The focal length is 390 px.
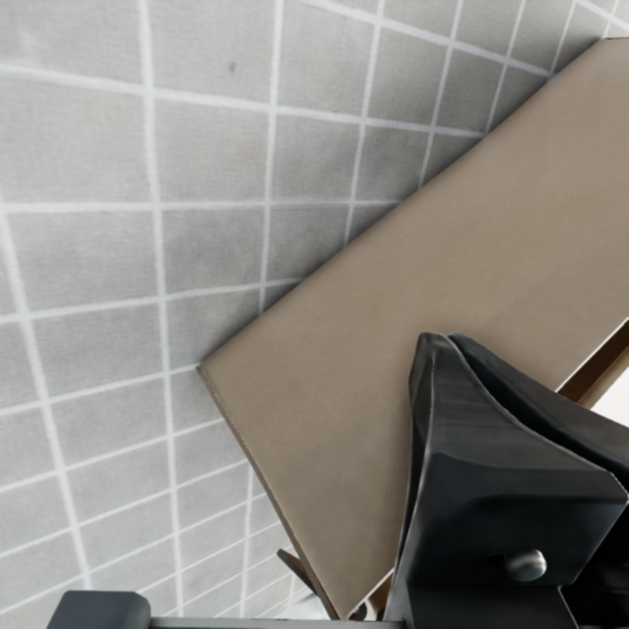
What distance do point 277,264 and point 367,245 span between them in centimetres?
4.8

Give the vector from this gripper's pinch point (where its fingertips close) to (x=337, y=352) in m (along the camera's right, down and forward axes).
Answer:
(-0.029, 0.002, 0.033)

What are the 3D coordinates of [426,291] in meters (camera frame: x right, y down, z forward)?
(0.045, -0.009, 0.160)

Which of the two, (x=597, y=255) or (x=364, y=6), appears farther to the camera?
(x=364, y=6)

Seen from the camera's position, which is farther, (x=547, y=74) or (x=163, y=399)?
(x=547, y=74)

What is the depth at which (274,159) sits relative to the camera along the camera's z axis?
168mm

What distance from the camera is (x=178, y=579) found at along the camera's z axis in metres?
0.256

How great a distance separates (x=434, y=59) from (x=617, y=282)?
5.34 inches

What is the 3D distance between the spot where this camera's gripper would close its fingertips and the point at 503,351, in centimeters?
2.5

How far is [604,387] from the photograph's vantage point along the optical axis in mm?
120

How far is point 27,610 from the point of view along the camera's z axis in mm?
200

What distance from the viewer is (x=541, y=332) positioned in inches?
5.06

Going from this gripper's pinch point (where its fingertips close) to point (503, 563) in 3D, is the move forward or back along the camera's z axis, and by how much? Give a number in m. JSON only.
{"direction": "back", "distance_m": 0.069}

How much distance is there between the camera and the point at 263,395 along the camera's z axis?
15.7cm

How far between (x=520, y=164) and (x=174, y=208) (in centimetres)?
17.0

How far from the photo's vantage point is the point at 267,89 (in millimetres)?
155

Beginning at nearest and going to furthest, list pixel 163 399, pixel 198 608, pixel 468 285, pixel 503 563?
pixel 503 563 → pixel 468 285 → pixel 163 399 → pixel 198 608

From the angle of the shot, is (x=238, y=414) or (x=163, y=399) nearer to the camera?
(x=238, y=414)

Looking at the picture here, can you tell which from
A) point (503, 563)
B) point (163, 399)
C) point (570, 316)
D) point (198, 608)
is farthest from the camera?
point (198, 608)

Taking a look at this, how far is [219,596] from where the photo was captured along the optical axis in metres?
0.291

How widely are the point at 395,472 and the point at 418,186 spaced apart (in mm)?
163

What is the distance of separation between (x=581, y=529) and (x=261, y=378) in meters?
0.126

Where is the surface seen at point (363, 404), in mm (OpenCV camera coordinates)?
(17, 31, 134)

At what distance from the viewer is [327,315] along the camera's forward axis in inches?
6.90

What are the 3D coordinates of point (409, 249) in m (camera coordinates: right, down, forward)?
(0.045, -0.030, 0.185)

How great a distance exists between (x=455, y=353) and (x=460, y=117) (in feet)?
0.569

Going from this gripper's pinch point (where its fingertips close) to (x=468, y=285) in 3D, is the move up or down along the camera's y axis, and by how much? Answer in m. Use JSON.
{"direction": "up", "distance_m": 0.025}
